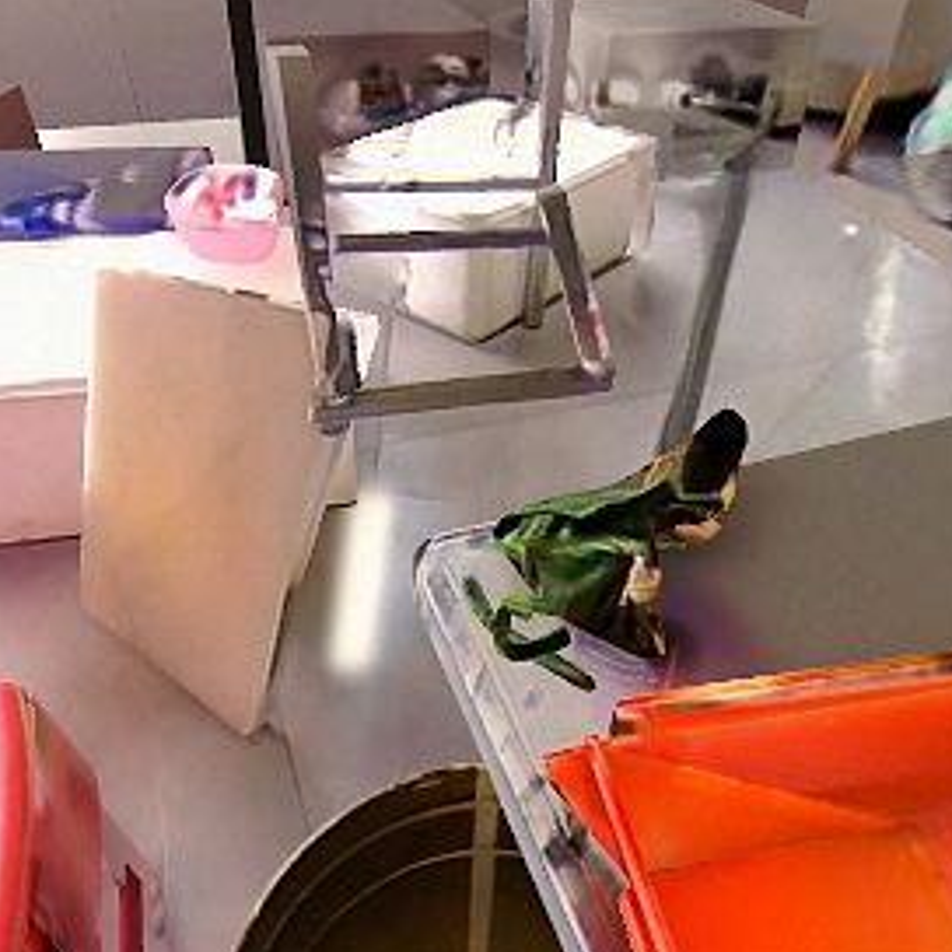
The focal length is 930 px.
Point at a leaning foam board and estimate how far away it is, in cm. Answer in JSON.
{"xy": [215, 369], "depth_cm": 98.5}
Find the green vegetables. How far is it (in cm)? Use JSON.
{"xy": [565, 554], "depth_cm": 44.7}
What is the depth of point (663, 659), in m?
0.436
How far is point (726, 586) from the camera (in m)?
0.477
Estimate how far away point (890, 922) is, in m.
0.340
